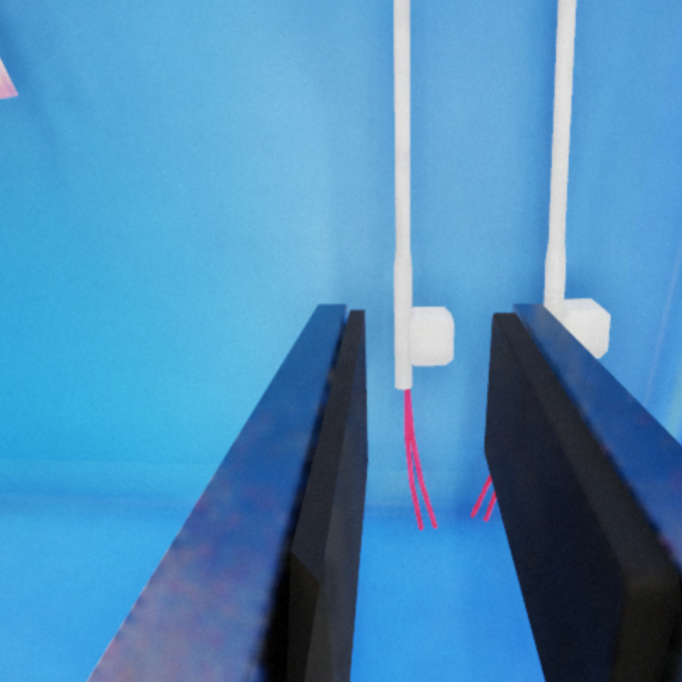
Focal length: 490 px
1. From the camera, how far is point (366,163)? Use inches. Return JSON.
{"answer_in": 2.9}
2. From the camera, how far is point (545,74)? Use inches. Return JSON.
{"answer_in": 2.5}
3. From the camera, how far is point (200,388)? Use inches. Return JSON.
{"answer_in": 3.7}
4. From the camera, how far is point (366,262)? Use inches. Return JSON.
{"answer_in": 3.1}
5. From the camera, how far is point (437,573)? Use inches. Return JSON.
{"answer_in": 3.6}
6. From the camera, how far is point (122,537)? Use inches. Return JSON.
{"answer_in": 4.0}
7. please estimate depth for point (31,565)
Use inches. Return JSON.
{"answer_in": 3.8}
